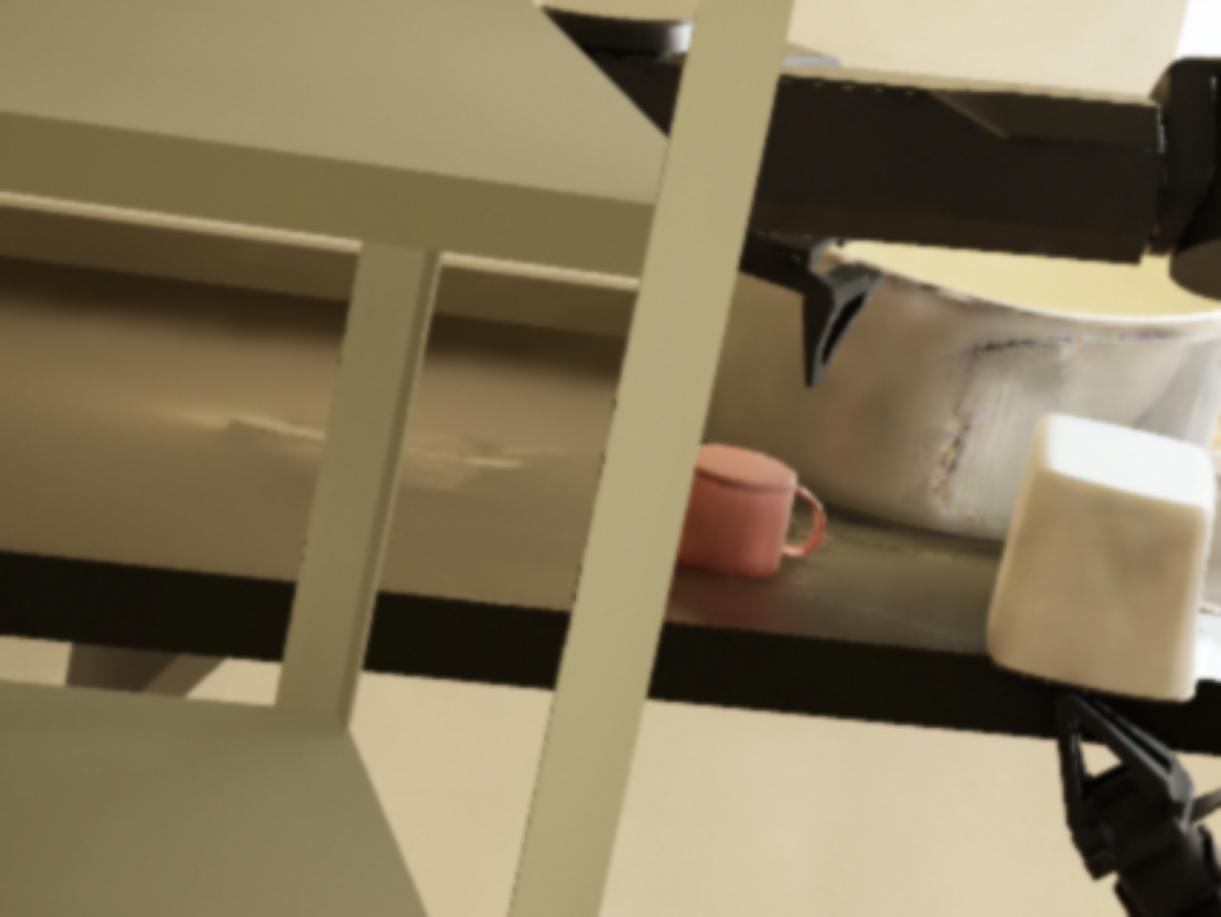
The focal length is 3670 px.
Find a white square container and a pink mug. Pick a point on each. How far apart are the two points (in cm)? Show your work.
White square container: at (1090, 491), depth: about 222.5 cm
Pink mug: at (732, 514), depth: about 230.1 cm
Gap in the image plane: about 21.8 cm
Depth gap = 230.1 - 222.5 = 7.6 cm
Total distance = sqrt(gap in the image plane^2 + depth gap^2) = sqrt(21.8^2 + 7.6^2) = 23.1 cm
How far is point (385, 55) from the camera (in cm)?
130.6
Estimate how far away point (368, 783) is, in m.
1.583
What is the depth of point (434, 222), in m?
1.150
